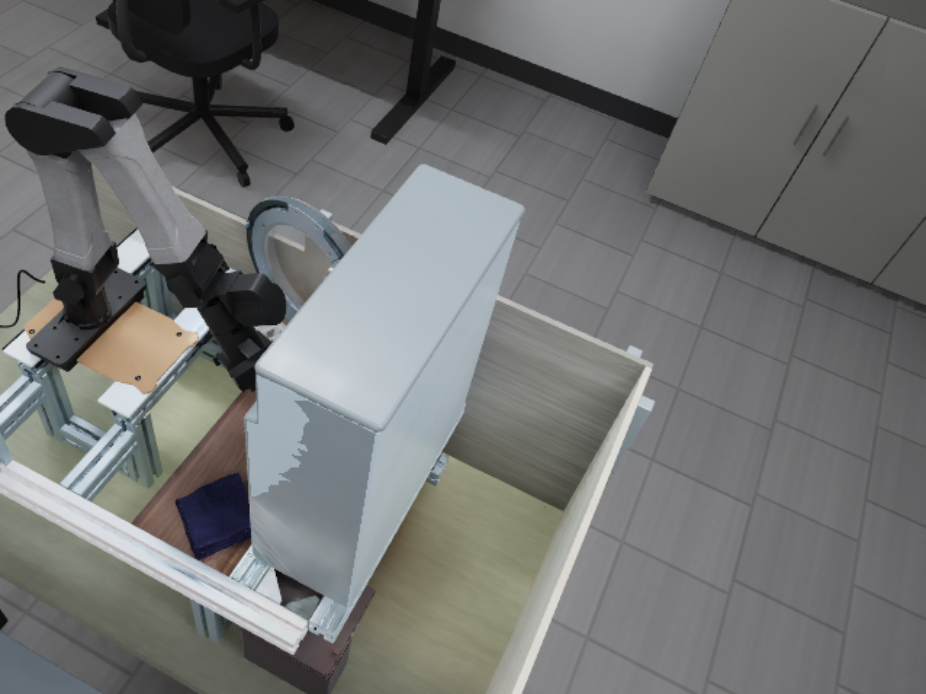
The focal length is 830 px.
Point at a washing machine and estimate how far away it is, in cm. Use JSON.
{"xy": [354, 385], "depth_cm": 79.8}
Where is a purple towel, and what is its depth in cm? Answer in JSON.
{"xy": [203, 523], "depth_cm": 120.4}
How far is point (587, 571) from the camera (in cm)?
219.7
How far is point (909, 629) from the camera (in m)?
2.206
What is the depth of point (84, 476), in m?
1.193
